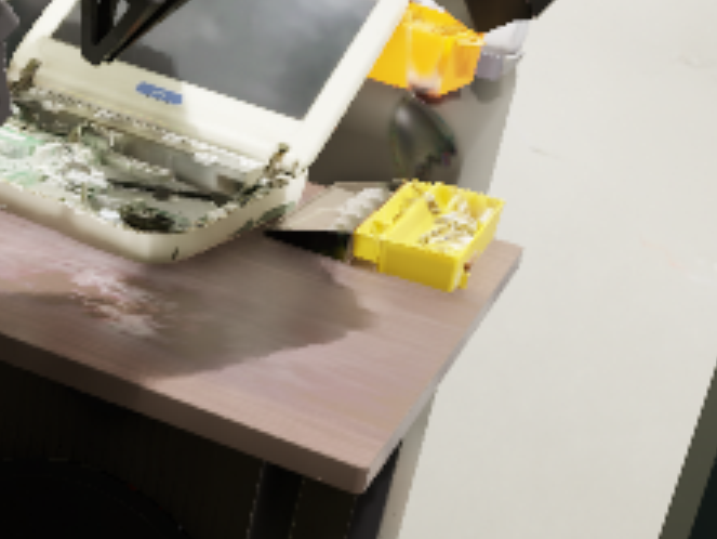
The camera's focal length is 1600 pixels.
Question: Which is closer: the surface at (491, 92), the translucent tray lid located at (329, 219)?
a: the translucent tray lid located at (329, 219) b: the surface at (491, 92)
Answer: a

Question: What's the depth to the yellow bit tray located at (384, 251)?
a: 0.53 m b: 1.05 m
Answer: b

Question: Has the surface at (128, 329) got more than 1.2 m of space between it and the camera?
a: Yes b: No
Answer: b

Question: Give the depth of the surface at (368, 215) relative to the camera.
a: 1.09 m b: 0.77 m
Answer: a

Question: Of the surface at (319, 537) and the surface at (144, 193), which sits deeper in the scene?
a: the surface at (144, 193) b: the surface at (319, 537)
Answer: b

